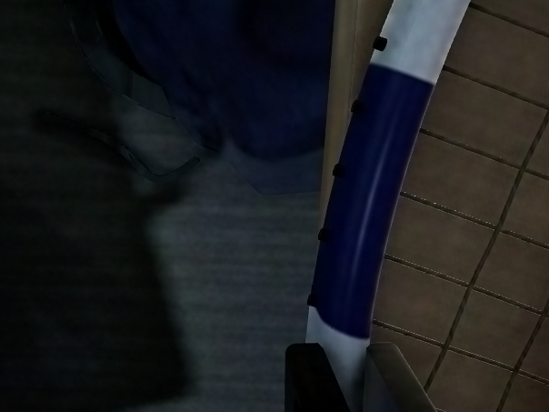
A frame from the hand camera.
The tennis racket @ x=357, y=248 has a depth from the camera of 15.5 cm.
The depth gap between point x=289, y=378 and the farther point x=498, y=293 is 3.5 cm.
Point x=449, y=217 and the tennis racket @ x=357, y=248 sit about 4.0 cm from each other.
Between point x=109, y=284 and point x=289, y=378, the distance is 82.3 cm.
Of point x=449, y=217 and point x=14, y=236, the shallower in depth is point x=449, y=217.
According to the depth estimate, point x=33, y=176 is 91.3 cm from the camera.
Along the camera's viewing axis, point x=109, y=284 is 95.2 cm out.
